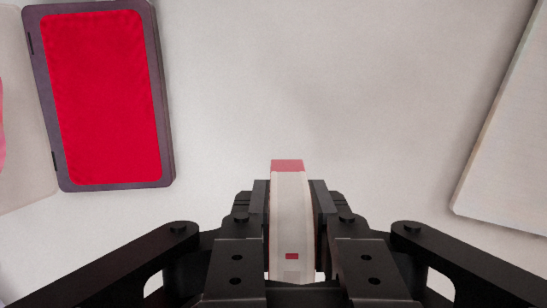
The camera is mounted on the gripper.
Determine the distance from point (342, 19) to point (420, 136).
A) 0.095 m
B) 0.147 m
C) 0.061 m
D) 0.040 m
A
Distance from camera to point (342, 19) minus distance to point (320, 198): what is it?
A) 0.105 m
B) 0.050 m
A
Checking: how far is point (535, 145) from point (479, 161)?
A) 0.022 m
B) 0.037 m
B
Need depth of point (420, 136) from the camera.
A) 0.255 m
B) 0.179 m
A
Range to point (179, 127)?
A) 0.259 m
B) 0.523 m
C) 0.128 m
A
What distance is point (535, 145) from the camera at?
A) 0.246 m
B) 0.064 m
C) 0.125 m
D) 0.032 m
A
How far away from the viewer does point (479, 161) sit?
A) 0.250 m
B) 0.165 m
A
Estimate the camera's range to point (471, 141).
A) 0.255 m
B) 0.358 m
A
